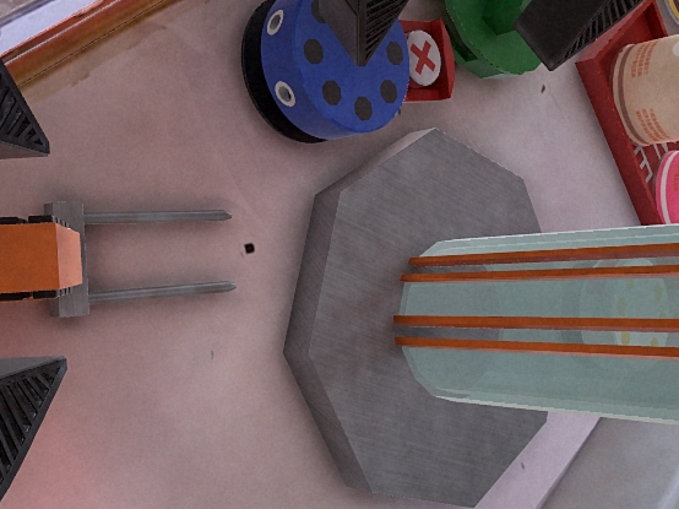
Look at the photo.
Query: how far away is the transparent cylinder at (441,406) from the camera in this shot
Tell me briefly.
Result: I'd estimate 37.6 cm.
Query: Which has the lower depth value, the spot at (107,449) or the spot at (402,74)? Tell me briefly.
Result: The spot at (107,449) is the nearer one.
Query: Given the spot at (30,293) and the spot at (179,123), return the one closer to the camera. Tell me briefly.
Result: That's the spot at (30,293).
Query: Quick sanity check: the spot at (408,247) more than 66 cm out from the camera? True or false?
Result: False
